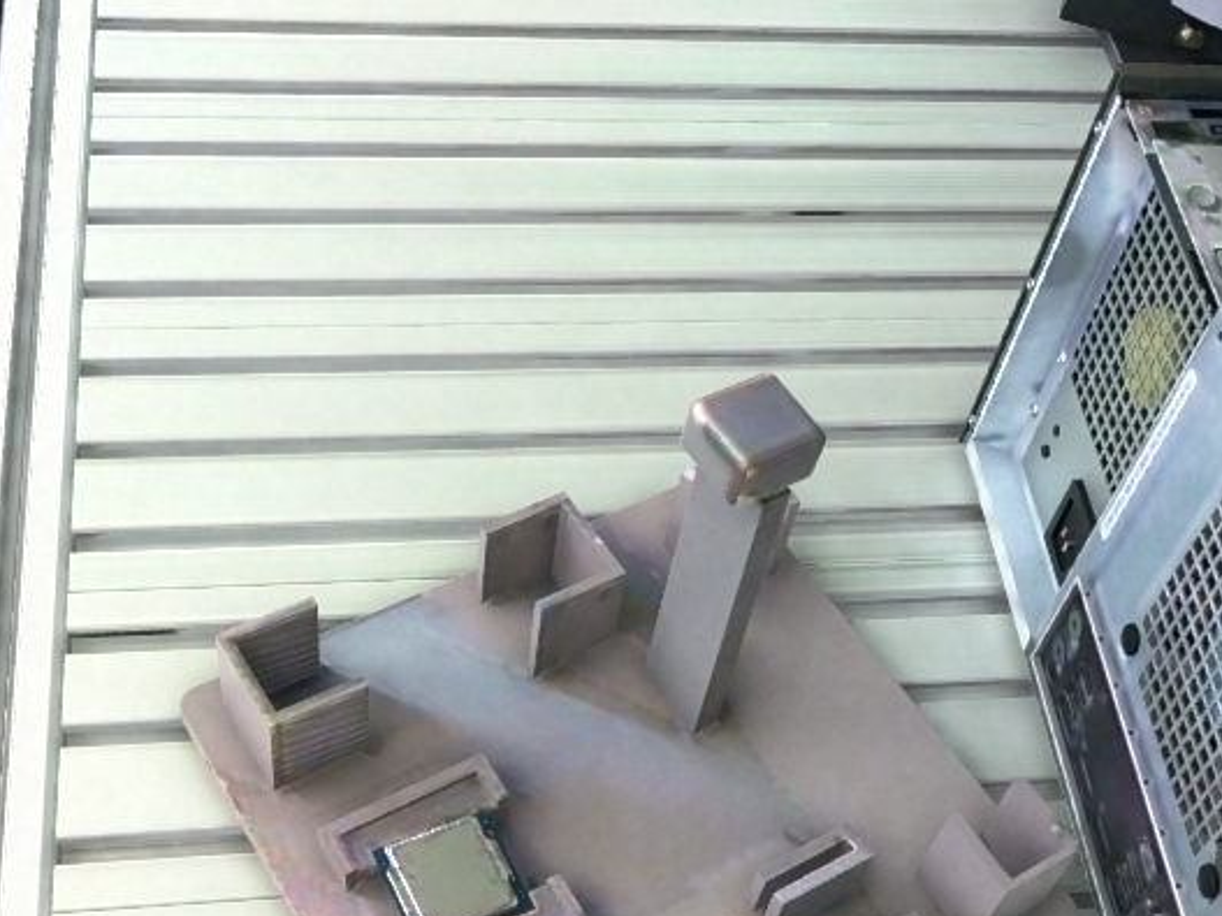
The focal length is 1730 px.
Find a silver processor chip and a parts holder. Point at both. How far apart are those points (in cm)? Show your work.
Silver processor chip: at (455, 891), depth ≈ 51.6 cm
Parts holder: at (641, 824), depth ≈ 55.2 cm
Gap in the image plane ≈ 5.8 cm
Depth gap = 55.2 − 51.6 = 3.6 cm
Distance = √(gap in the image plane² + depth gap²) = √(5.8² + 3.6²) = 6.8 cm
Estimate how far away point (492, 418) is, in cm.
64.8
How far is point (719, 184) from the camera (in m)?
0.735
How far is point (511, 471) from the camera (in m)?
0.635
